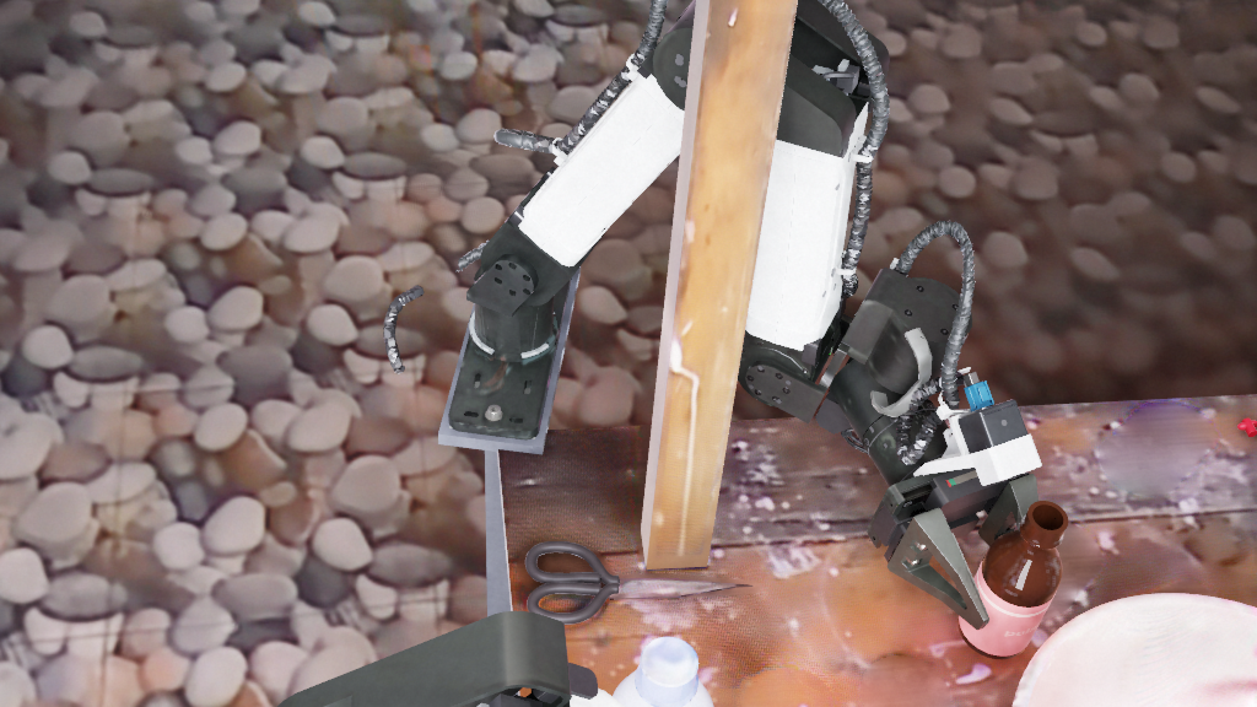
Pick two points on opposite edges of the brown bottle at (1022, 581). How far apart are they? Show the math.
Actual span ≈ 4.8 cm
Edges: (982, 561), (1052, 596)
Apparent span = sqrt((1052 - 982)^2 + (596 - 561)^2) = 78 px
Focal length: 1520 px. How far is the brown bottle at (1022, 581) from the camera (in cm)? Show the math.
Depth = focal length * actual span / apparent span = 1520 * 4.8 / 78 = 93.5 cm
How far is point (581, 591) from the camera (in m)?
1.060
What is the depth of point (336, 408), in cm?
211.4
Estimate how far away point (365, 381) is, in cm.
215.2
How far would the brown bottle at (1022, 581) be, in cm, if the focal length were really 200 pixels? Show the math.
Depth = focal length * actual span / apparent span = 200 * 4.8 / 78 = 12.3 cm
